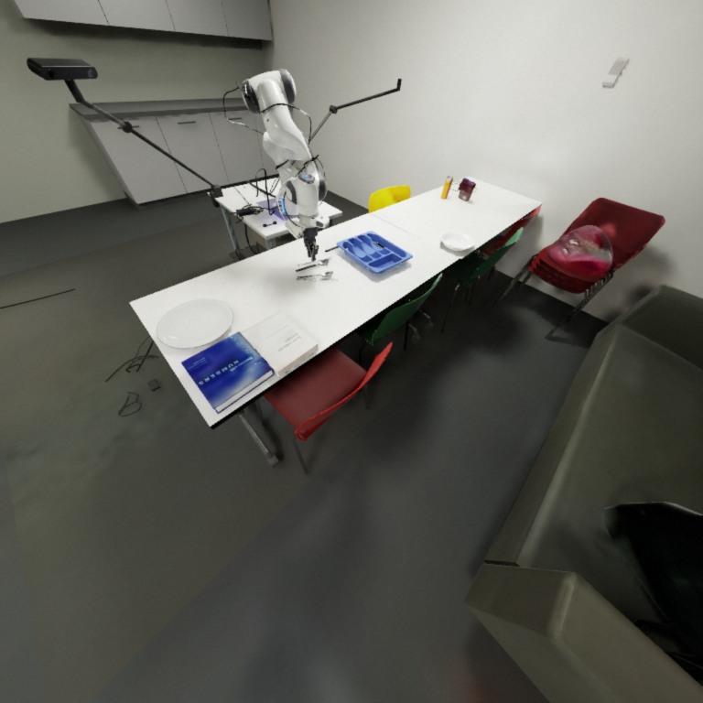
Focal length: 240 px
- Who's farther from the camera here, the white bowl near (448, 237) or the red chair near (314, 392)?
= white bowl
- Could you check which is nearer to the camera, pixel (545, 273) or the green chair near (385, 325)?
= green chair near (385, 325)
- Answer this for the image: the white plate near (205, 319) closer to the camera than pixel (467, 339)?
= Yes.
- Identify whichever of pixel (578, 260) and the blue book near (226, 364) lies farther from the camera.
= pixel (578, 260)
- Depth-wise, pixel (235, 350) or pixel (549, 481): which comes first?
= pixel (235, 350)
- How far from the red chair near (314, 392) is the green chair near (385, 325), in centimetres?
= 47.4
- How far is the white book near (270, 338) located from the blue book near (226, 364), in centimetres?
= 17.6
